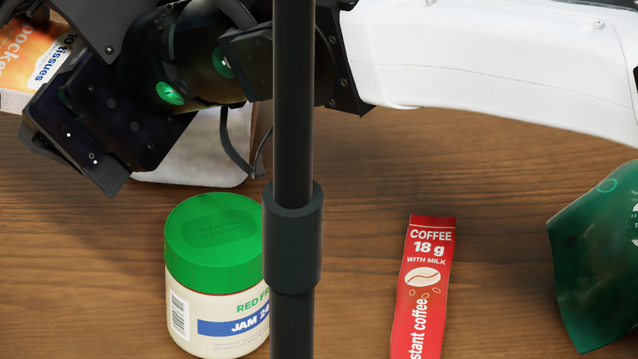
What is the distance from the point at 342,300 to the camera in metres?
1.49

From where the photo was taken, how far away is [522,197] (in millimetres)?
1561

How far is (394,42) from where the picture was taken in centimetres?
102.3

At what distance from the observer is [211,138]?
5.025 feet

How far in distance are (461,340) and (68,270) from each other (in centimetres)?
25.9

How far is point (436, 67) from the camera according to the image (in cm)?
101.5

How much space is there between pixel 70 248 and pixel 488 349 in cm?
28.2

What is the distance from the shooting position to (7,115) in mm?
1613

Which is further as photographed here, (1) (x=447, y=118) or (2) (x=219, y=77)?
(1) (x=447, y=118)

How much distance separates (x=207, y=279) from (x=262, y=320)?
60 mm

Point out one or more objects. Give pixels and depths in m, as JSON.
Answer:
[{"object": "red narrow packet", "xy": [422, 275], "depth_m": 1.490}]

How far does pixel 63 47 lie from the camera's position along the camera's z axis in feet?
4.22

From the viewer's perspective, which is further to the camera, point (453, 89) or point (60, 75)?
point (60, 75)

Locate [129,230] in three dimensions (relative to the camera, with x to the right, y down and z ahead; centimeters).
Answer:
(-12.5, 3.4, 152.9)

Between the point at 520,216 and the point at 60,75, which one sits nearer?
the point at 60,75

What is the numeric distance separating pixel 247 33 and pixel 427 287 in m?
0.44

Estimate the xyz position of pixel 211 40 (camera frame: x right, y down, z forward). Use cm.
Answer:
(-5.2, -6.7, 112.0)

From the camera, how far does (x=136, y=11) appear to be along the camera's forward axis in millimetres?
1197
